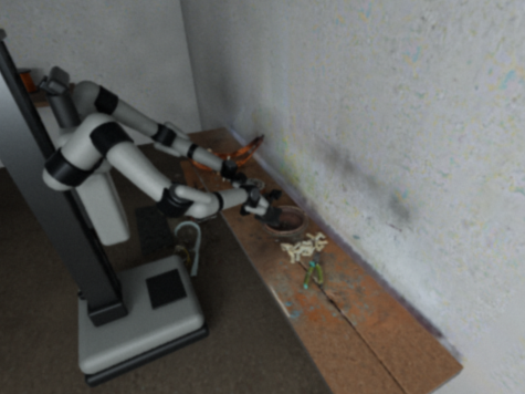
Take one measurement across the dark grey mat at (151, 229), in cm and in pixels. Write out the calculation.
Actual span ≈ 19.4 cm
Edge pixels: (138, 232), (168, 226)
Apparent span = sqrt((168 - 138)^2 + (232 - 226)^2) = 31 px
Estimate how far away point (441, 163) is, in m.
0.779
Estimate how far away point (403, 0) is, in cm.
74.7
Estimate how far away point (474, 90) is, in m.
0.657
